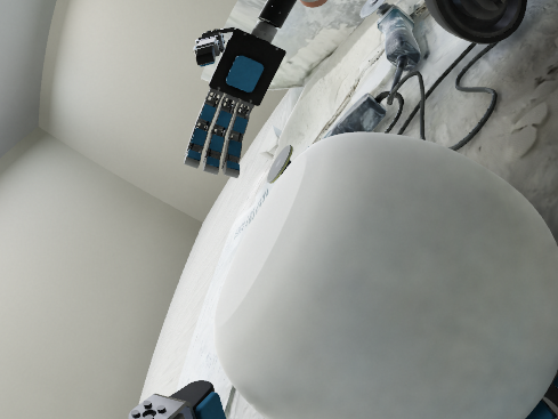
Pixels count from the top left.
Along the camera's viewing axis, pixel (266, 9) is 16.7 inches out.
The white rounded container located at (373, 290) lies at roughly 3.6 inches from the camera.
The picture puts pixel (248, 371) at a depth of 4.5 inches.
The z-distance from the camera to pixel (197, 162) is 18.0 inches.
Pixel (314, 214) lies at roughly 4.4 inches from the camera.
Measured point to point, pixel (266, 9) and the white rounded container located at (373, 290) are 19.6 inches apart.
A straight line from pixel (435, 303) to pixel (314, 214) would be 2.2 inches long.
